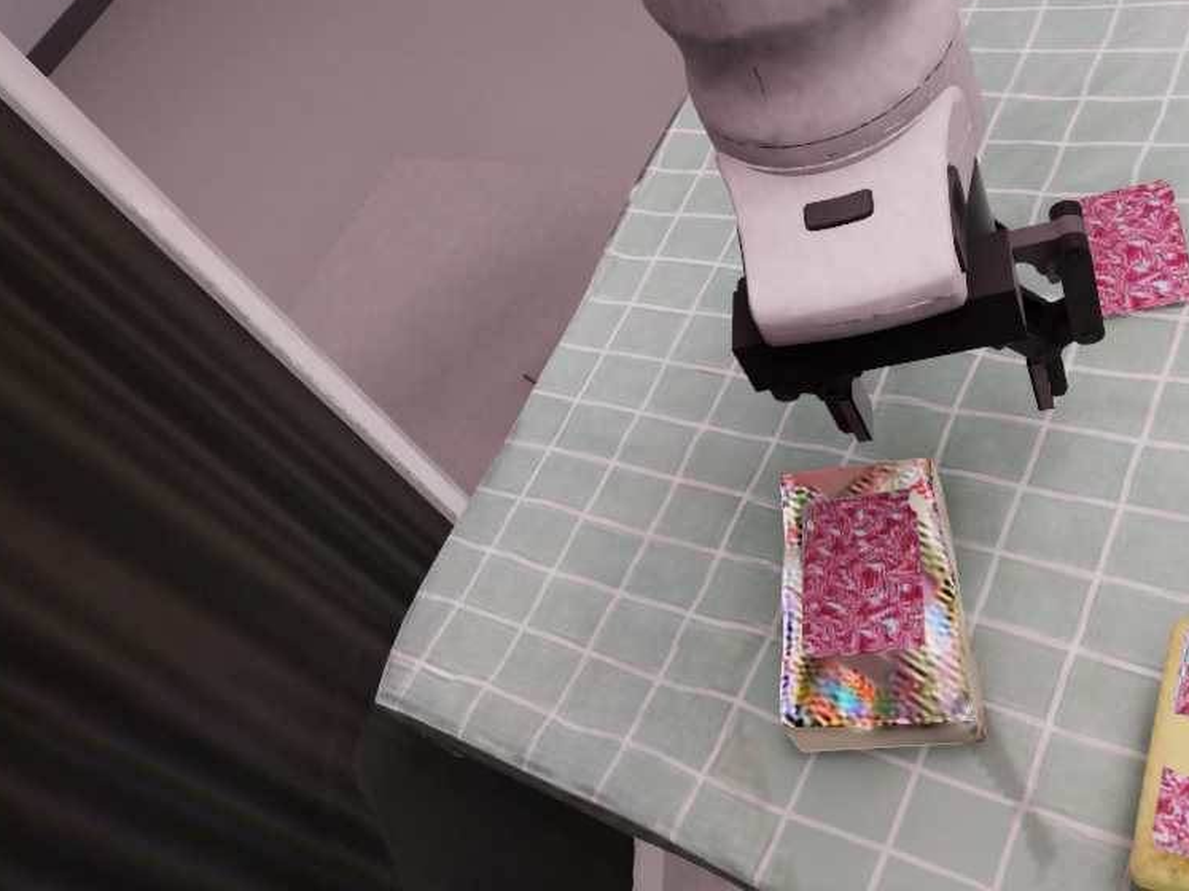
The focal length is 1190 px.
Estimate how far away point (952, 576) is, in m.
0.545
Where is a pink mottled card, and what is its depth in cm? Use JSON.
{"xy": [857, 536], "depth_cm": 57.4}
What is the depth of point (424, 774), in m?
0.771
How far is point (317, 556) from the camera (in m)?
0.718
